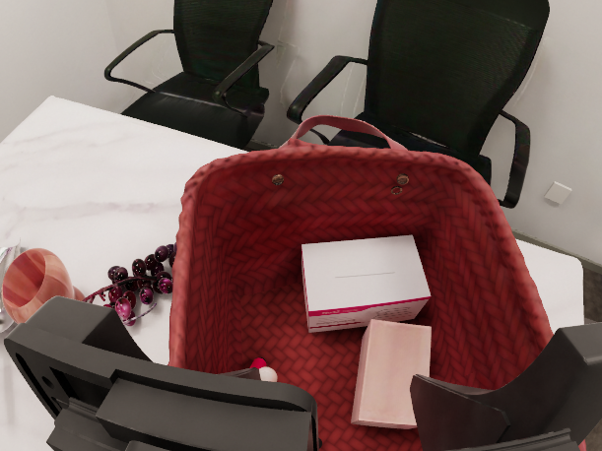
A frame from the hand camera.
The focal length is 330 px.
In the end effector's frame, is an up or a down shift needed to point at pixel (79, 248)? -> Down.
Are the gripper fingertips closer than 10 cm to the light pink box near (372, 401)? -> Nope.
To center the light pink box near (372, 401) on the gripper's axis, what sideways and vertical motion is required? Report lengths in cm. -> 2.7 cm right and 11.7 cm down.
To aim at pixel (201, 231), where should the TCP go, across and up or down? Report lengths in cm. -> 11.2 cm left and 2.5 cm up.
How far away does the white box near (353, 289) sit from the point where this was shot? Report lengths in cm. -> Around 32.1 cm.
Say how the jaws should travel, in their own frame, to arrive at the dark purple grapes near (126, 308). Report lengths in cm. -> 24.4 cm left, 8.1 cm down and 13.8 cm forward.
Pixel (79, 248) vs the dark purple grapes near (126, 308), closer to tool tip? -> The dark purple grapes near (126, 308).
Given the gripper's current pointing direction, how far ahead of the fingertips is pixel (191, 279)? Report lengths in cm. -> Around 7.5 cm.
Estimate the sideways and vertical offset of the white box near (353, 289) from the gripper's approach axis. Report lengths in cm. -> 1.0 cm right and 5.6 cm down.
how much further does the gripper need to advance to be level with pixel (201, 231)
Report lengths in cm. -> Around 11.8 cm.
